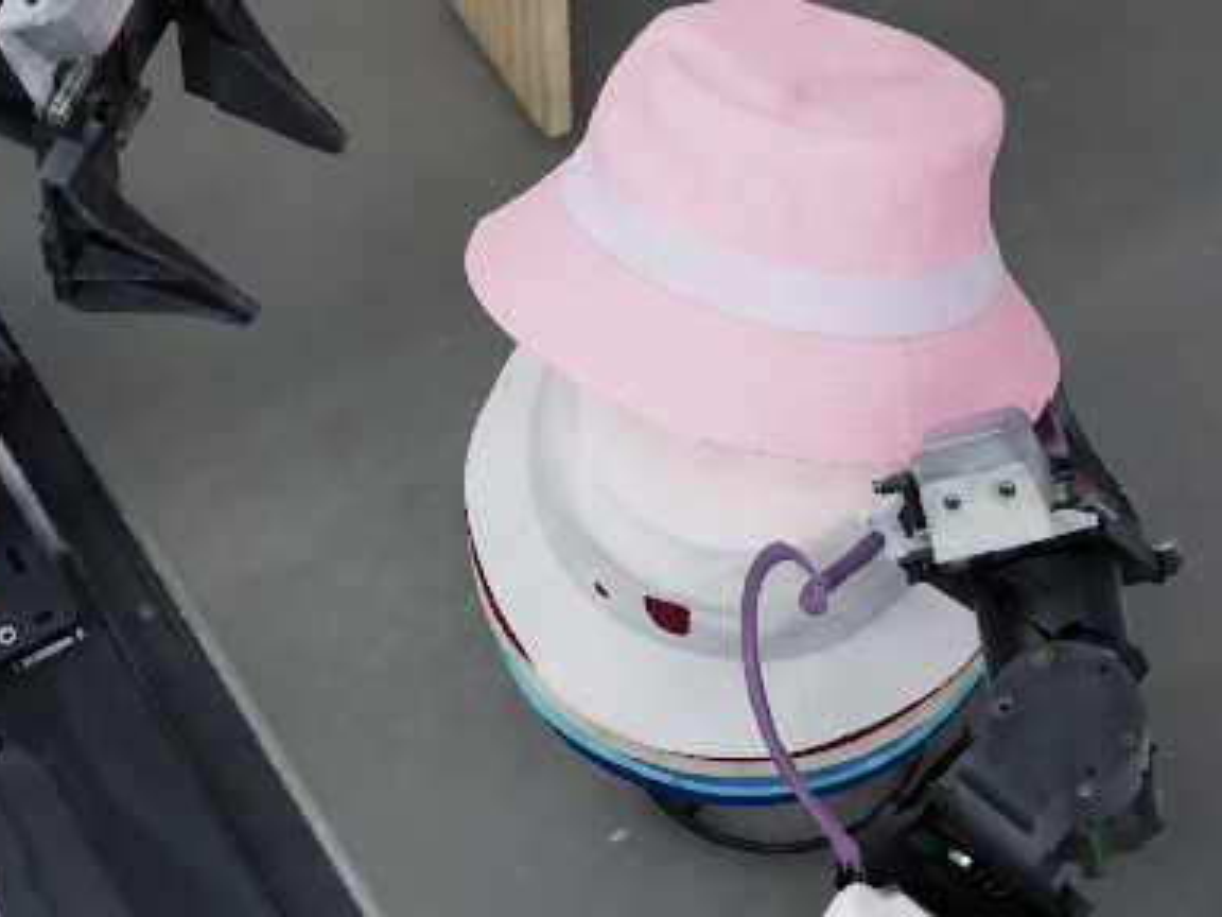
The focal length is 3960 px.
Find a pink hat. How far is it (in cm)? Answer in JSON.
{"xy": [771, 307], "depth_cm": 149.5}
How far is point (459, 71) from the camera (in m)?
2.080
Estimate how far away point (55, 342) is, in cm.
200.8
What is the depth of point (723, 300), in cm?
149.8
